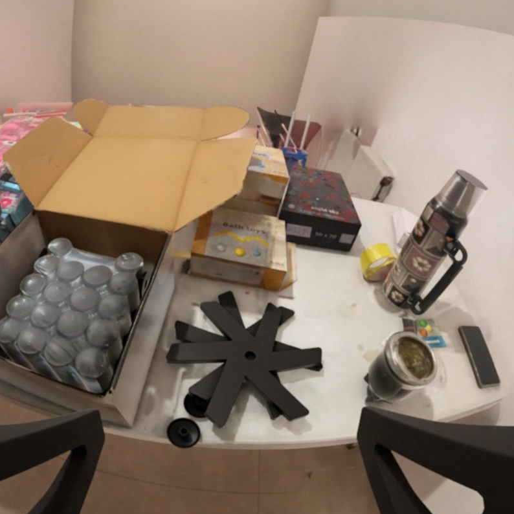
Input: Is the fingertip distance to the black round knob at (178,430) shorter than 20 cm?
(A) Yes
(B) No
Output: (B) No
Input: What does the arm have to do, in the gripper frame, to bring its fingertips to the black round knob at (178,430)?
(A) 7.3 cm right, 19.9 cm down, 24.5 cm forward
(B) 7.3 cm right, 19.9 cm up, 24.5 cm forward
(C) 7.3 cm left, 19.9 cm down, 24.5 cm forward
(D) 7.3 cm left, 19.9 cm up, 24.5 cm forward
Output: (C) 7.3 cm left, 19.9 cm down, 24.5 cm forward
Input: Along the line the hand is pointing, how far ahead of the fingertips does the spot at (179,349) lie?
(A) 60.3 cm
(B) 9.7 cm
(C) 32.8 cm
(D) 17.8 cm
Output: (C) 32.8 cm
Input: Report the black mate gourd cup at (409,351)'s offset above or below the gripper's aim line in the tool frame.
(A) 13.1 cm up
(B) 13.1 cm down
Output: (B) 13.1 cm down
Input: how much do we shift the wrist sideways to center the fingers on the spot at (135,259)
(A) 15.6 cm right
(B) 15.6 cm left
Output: (B) 15.6 cm left
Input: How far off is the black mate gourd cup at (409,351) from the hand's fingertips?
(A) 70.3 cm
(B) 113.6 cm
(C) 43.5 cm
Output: (C) 43.5 cm
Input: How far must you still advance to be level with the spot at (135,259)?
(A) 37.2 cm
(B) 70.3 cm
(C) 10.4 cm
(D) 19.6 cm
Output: (A) 37.2 cm
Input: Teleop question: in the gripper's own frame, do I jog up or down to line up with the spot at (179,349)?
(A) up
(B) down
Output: (B) down
